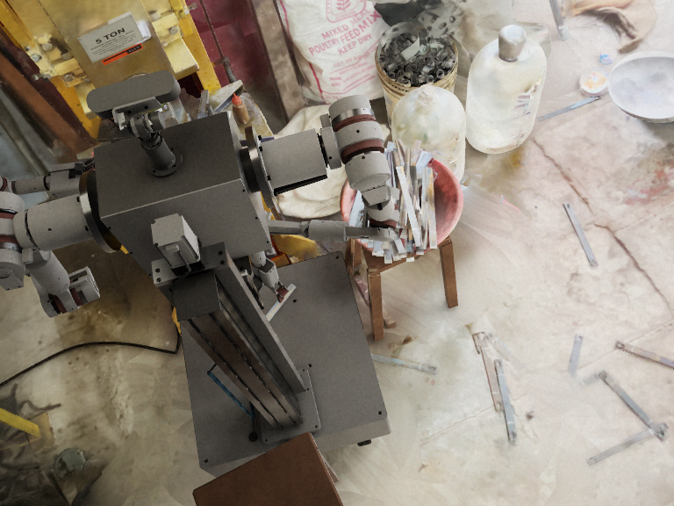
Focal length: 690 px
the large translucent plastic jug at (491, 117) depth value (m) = 2.6
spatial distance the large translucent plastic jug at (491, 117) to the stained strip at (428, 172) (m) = 0.6
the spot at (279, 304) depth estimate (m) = 2.2
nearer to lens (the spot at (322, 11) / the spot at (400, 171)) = spot at (400, 171)
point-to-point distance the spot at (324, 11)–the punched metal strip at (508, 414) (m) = 1.6
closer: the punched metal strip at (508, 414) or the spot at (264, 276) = spot at (264, 276)
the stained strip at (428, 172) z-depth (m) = 2.1
